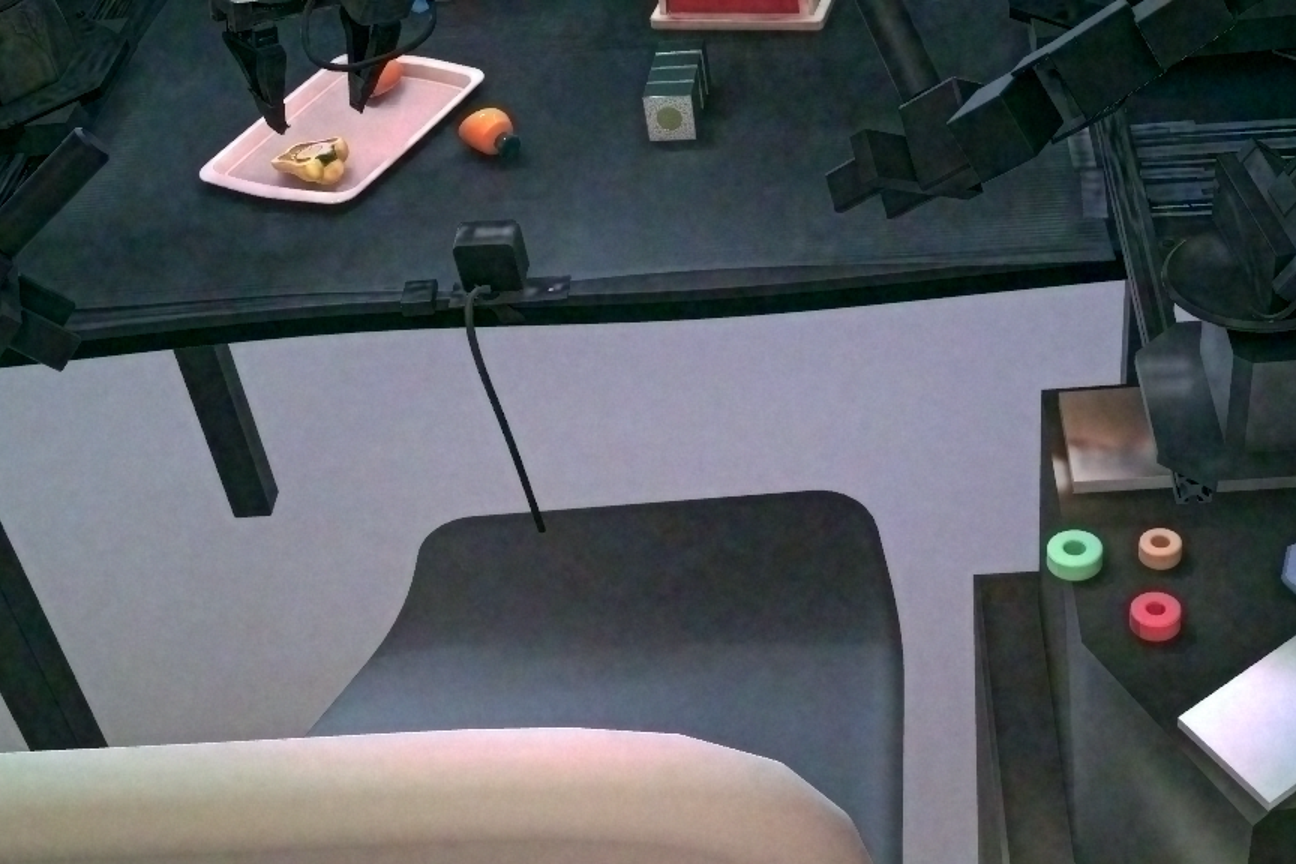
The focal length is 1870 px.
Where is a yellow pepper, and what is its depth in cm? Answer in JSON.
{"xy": [321, 164], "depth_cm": 143.3}
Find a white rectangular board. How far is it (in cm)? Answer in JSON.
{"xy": [1275, 756], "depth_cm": 113.1}
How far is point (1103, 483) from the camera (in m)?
1.334
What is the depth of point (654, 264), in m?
1.324
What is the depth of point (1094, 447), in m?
1.358
